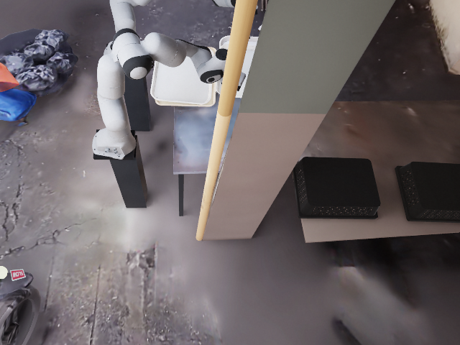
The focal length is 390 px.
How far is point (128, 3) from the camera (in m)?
2.007
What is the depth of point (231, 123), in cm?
218.2
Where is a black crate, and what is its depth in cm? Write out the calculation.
Location: (330, 180)
Edge pixels: (294, 187), (377, 187)
Size in the image = 377 - 294 = 83 px
Actual size ≈ 38.5 cm
Depth = focal length · actual size / size in the image = 390 · 38.5 / 83 = 180.9 cm
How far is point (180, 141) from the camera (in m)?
2.116
